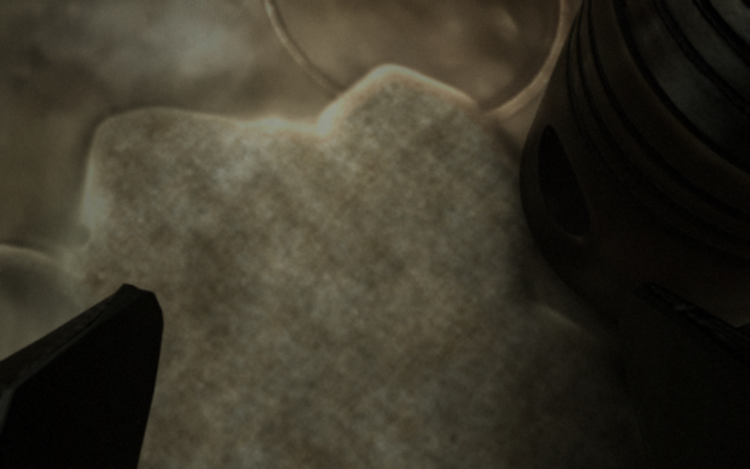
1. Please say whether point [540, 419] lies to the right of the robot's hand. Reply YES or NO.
YES
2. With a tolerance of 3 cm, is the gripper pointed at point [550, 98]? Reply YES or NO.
NO
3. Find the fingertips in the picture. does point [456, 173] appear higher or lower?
Point [456, 173] is higher in the picture.
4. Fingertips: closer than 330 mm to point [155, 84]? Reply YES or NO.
YES
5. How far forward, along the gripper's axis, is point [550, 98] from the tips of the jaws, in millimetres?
Around 96 mm to go.
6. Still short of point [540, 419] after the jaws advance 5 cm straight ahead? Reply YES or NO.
NO
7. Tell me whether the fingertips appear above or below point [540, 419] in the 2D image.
In the 2D image, the fingertips are above point [540, 419].
